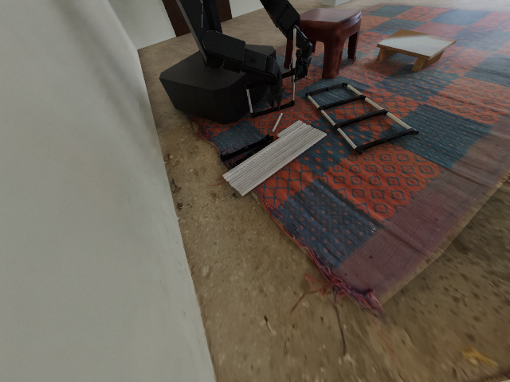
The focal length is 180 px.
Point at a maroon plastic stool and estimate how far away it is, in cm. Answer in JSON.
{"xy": [339, 22], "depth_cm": 109.1}
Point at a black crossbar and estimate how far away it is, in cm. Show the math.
Position in the image: (258, 150)
Opposite edges: (229, 167), (274, 137)
Span in pixels = √((274 - 229)² + (167 - 137)²) = 54 px
Physical span ≈ 29.9 cm
Depth = focal length · physical span / span in pixels = 180 · 29.9 / 54 = 99.7 cm
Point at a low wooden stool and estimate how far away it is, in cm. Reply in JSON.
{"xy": [424, 48], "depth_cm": 114.1}
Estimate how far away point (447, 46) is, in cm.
111.1
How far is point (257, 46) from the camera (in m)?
1.206
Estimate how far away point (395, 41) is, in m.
1.257
